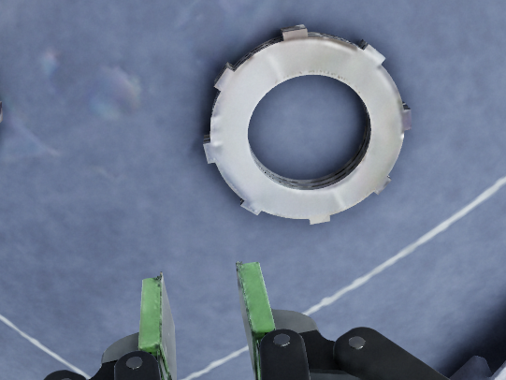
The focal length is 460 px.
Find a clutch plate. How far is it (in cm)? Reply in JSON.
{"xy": [245, 171], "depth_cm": 23.3}
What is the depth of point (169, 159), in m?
0.245
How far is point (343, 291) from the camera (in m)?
0.287
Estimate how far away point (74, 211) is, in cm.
26.7
